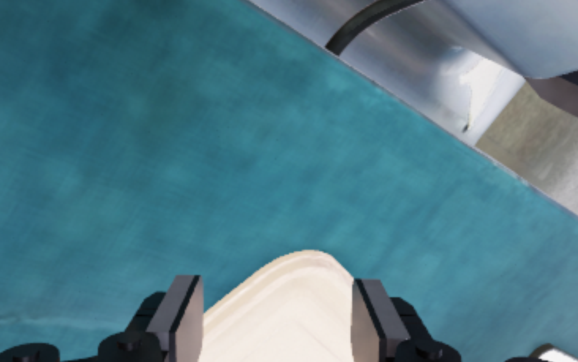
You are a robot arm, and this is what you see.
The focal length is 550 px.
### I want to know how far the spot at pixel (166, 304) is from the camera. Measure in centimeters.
Its depth is about 13.0cm.

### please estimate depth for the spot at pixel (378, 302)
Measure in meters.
0.135m, roughly.

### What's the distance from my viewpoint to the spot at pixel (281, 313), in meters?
Estimated at 0.278m.

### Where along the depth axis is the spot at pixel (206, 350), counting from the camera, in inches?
10.8in from the camera.

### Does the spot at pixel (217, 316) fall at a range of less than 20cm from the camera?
no

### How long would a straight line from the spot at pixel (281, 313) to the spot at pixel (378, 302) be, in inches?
approx 5.9in

